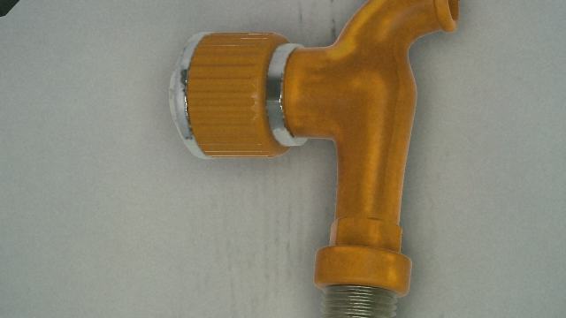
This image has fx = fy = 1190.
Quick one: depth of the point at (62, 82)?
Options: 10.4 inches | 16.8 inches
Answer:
16.8 inches
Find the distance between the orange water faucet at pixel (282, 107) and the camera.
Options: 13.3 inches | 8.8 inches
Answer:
13.3 inches
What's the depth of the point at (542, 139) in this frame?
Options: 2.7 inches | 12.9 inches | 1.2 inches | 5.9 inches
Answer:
12.9 inches
